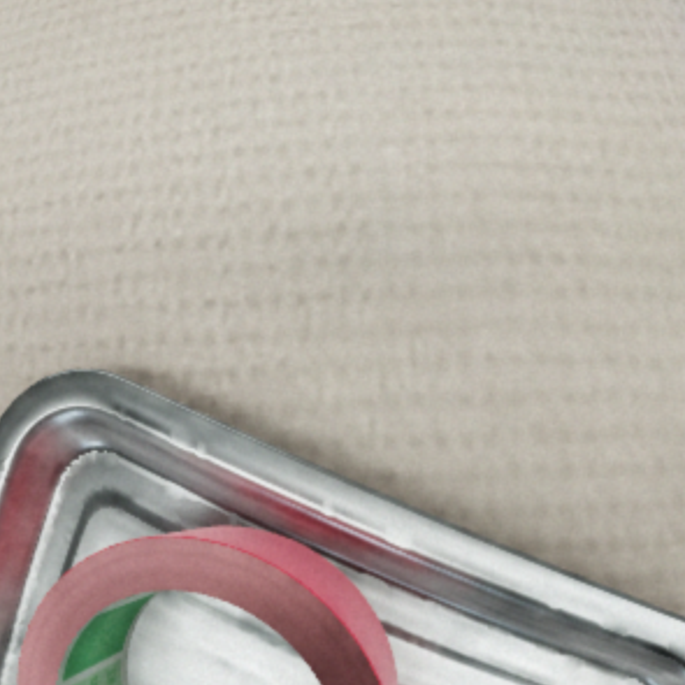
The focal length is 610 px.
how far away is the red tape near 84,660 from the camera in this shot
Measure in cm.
about 14.2 cm
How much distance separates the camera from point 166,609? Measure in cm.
about 17.5 cm
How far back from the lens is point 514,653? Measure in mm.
about 160 mm
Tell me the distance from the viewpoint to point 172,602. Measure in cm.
about 17.5 cm
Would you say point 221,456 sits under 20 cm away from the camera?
yes
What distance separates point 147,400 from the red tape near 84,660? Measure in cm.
about 7.7 cm
